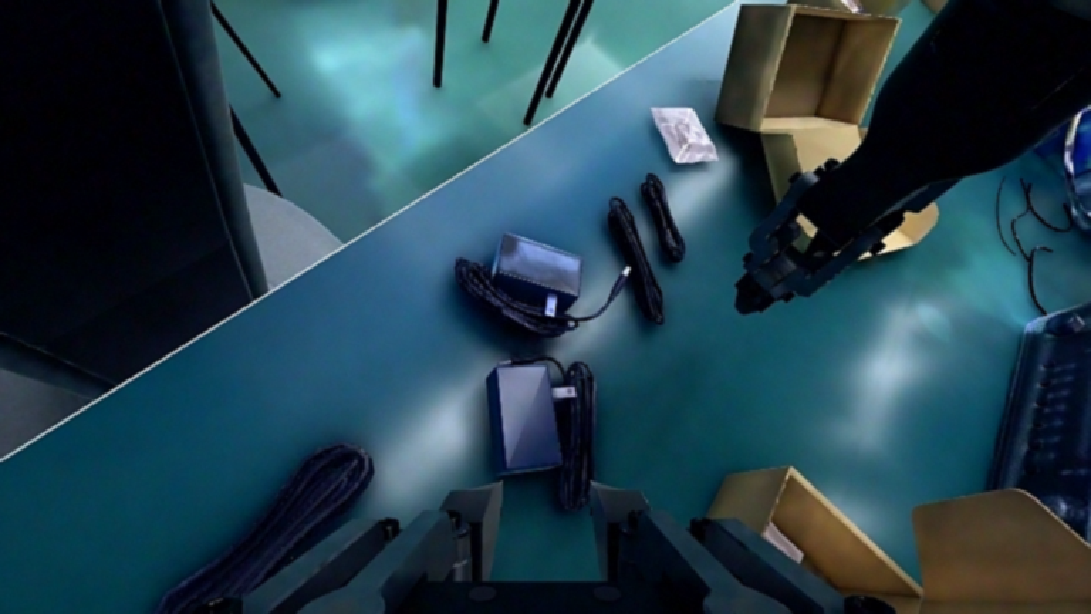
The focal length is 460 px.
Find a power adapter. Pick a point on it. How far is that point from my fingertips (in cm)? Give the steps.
Where the fingertips would meet: at (545, 486), depth ≈ 16.8 cm
Power adapter: at (529, 385), depth ≈ 26.3 cm
Forward = object depth - fingertip depth = 26.3 - 16.8 = 9.5 cm
Right of the fingertips ≈ -0.9 cm
Down from the fingertips ≈ -2.0 cm
Total distance = √(forward² + right² + down²) = √(9.5² + (-0.9)² + (-2.0)²) = 9.7 cm
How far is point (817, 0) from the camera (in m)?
0.59
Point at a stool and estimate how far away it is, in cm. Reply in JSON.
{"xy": [237, 130], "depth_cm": 80.4}
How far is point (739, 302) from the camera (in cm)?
27.2
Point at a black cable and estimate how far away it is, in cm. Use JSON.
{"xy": [666, 246], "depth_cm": 37.0}
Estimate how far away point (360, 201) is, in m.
1.13
